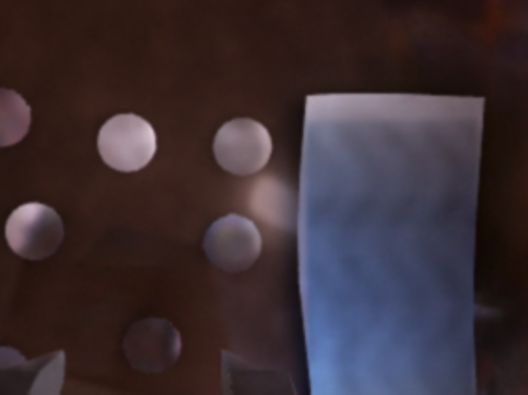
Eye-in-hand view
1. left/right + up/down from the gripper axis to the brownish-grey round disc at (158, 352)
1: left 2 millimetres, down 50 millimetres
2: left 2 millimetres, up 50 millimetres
1
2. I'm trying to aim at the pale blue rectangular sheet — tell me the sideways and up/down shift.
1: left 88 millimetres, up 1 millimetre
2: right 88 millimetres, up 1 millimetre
2
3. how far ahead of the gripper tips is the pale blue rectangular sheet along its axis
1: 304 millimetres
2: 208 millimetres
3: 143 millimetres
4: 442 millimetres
3
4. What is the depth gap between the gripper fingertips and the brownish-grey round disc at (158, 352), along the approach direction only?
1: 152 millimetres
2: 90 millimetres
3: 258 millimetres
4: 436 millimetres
1
